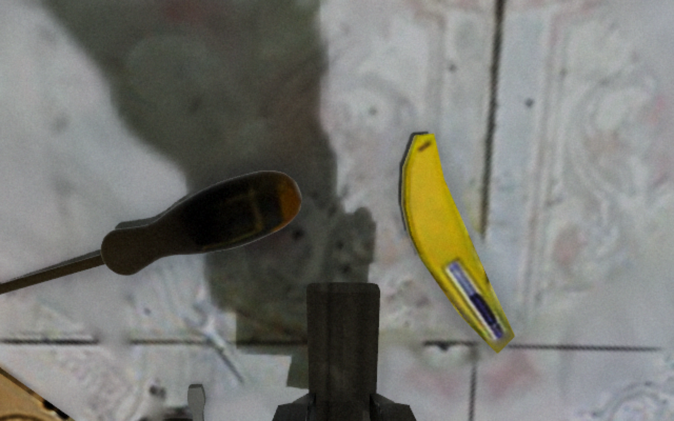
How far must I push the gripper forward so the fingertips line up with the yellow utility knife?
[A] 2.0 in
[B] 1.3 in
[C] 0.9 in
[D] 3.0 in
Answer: [B] 1.3 in
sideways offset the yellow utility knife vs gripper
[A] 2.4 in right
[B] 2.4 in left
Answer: [A] 2.4 in right
